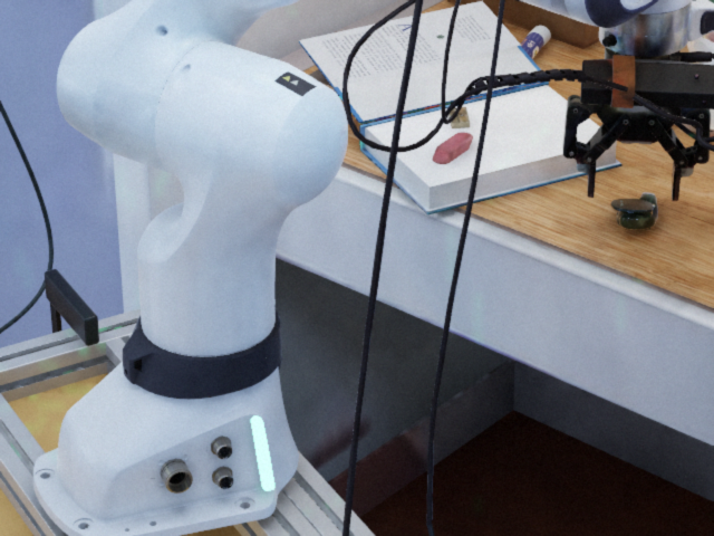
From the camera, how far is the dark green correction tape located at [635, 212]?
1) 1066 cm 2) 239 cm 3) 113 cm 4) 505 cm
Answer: 2
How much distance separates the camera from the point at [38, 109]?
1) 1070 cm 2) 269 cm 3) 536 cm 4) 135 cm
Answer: 2
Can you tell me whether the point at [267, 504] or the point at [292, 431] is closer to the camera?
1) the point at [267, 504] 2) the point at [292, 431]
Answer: 1
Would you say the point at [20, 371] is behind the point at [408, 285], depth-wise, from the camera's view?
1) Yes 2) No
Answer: 2
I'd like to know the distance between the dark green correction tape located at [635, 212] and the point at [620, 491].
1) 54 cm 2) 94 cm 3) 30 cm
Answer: 2
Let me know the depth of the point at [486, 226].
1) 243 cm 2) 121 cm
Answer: 1
